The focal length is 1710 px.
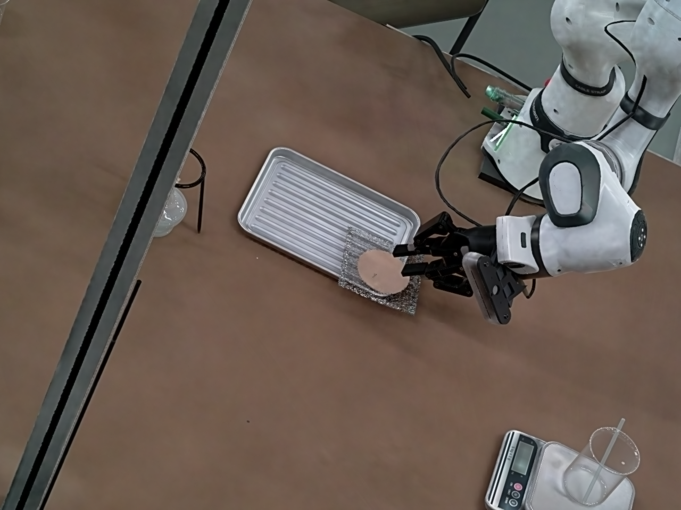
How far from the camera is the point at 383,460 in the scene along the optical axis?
7.681 feet

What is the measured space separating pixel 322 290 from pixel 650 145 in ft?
6.135

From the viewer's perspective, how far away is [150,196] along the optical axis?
1.624 m

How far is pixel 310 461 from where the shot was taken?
2297mm

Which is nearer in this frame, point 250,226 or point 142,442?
point 142,442

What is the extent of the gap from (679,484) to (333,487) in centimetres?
55.3

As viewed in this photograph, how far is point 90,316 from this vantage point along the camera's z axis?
5.795ft

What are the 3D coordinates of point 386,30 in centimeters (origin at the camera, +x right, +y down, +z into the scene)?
(7.9, -38.5, 291.9)

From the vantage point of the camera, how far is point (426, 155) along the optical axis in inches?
108.50

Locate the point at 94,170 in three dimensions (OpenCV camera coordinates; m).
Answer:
(-0.357, -0.123, 2.488)

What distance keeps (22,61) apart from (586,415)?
99.6 centimetres

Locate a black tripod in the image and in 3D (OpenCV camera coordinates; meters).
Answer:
[188, 185], at (-0.209, -0.096, 2.358)

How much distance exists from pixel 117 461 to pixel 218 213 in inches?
18.70

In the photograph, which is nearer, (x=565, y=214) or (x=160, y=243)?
(x=565, y=214)

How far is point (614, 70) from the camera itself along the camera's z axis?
8.604ft

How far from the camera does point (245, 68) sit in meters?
2.735

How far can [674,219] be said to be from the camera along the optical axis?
2873 millimetres
